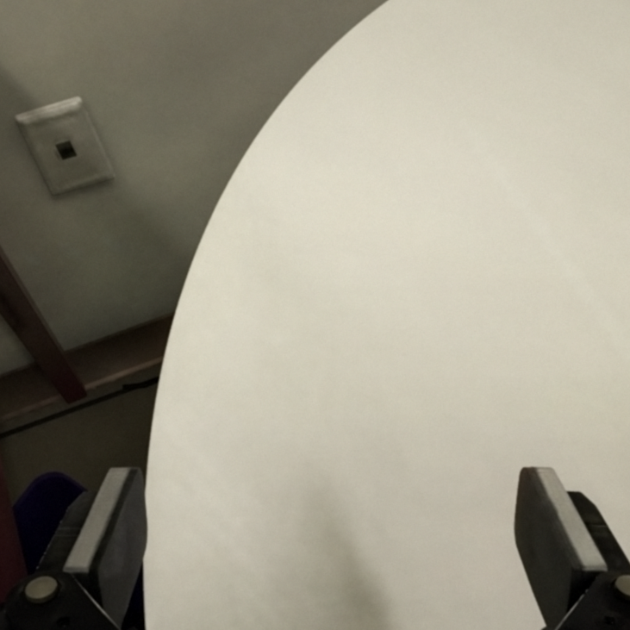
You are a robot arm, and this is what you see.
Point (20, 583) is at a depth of 0.131 metres.
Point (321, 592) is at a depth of 0.297 metres.
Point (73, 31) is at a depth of 0.728 metres.
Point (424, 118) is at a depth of 0.440 metres.
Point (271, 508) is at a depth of 0.316 metres.
